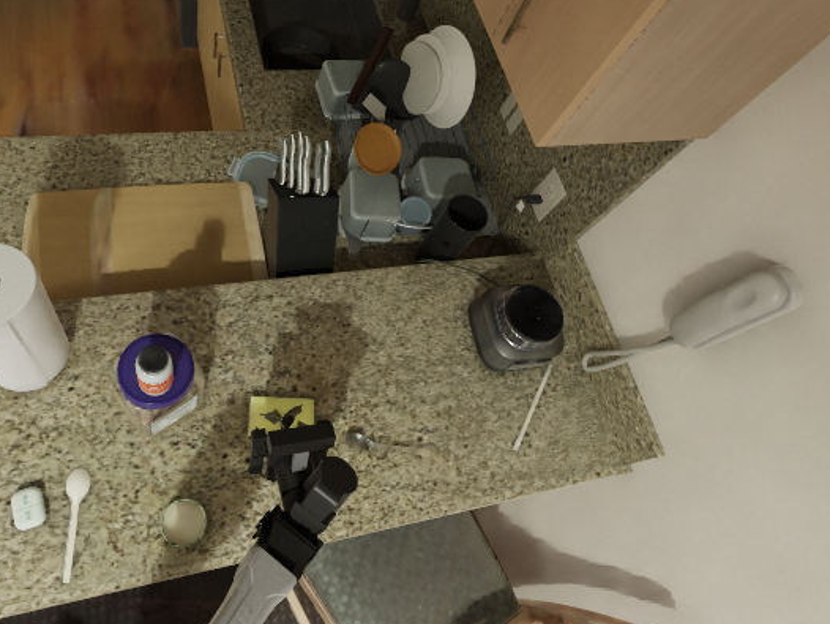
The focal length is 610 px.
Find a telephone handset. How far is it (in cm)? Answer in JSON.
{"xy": [723, 316], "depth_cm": 92.9}
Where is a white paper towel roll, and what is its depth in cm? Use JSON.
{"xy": [22, 316], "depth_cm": 84.7}
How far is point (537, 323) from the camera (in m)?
1.204
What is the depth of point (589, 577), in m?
1.401
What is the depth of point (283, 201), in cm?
121.5
